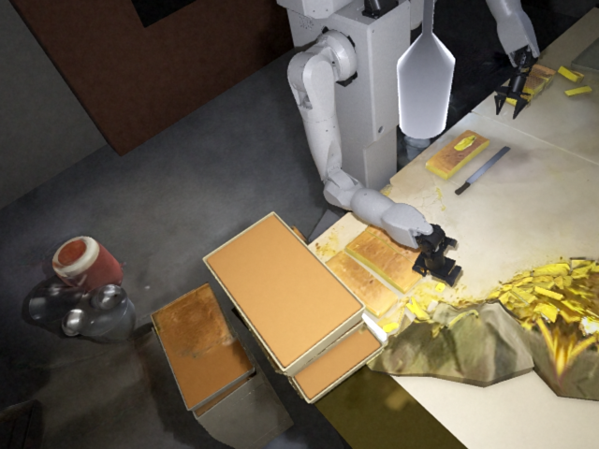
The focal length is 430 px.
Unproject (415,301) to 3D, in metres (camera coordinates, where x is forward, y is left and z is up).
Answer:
(1.400, -0.377, -0.252)

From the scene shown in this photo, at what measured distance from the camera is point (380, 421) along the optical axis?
121.5 cm

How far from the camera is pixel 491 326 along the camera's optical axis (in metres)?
1.239

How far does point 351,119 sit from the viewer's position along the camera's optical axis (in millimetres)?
1553

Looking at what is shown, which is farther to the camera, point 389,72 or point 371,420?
point 389,72

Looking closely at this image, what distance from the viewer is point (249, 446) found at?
201.1 cm

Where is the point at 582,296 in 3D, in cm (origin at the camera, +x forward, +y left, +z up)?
(127.2, -84.0, -21.2)

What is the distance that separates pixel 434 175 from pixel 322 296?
2.759 feet

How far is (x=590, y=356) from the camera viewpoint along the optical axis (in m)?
1.178

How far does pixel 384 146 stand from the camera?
169.4cm

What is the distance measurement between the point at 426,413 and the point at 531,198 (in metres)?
0.889

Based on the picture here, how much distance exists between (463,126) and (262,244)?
1117mm

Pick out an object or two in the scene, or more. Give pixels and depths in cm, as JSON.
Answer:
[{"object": "crumpled mound", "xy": [464, 339], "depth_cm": 125.4}, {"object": "thick rectangular block", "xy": [451, 158], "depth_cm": 172.4}, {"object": "sponge cake block", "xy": [380, 254], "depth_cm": 150.7}, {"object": "yellow chunk", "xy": [552, 268], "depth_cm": 138.9}]

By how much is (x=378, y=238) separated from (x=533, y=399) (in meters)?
0.677

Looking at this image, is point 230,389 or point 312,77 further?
point 230,389

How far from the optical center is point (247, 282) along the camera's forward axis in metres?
1.254

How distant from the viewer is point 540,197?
1582mm

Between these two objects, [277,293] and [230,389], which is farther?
[230,389]
